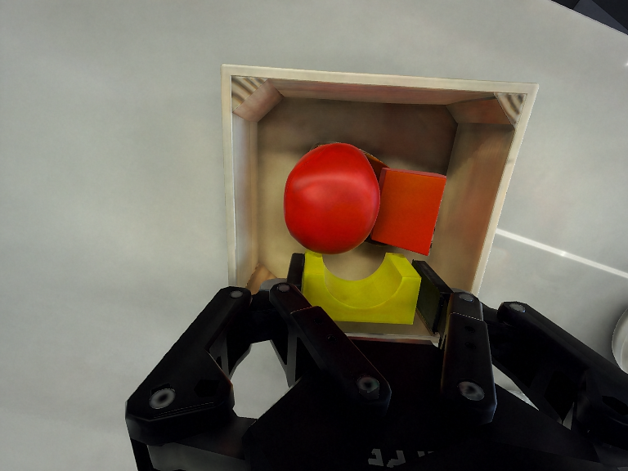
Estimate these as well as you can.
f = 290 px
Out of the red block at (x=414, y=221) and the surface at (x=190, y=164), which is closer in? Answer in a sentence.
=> Of the red block at (x=414, y=221) and the surface at (x=190, y=164), the camera is closer to the red block at (x=414, y=221).
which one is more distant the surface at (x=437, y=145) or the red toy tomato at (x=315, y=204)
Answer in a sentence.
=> In this photo, of the surface at (x=437, y=145) and the red toy tomato at (x=315, y=204), the more distant one is the surface at (x=437, y=145).
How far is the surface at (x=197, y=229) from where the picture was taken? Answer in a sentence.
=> The range from the camera to the surface at (x=197, y=229) is 0.206 m.
